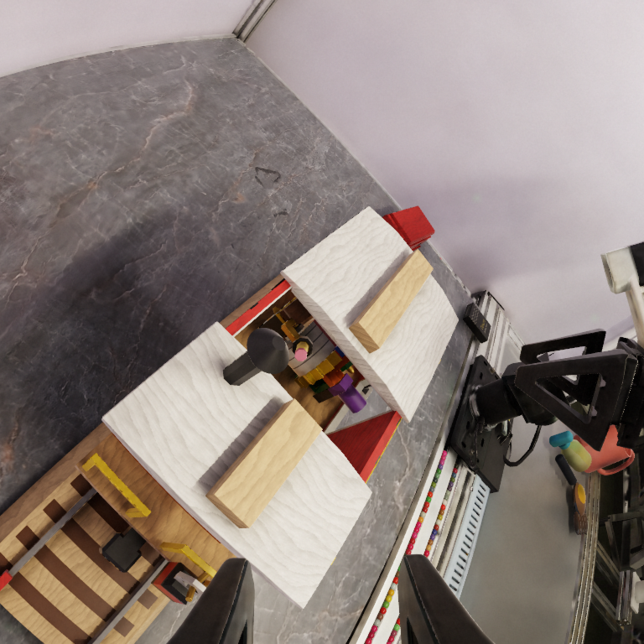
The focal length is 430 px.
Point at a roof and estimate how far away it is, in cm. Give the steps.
Pixel: (361, 262)
Opposite edges: (326, 236), (436, 367)
Apparent size = √((436 - 326)² + (367 - 236)²) = 171 px
Physical size ≈ 11.9 cm
Depth = focal length × physical size / apparent size = 430 × 11.9 / 171 = 29.9 cm
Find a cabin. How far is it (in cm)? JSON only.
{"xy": [276, 293], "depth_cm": 23.6}
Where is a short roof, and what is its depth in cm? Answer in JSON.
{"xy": [228, 446], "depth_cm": 17.2}
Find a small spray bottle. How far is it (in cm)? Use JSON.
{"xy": [566, 443], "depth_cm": 73.1}
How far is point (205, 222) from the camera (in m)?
0.454
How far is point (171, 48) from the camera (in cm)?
55.0
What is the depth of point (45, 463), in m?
0.260
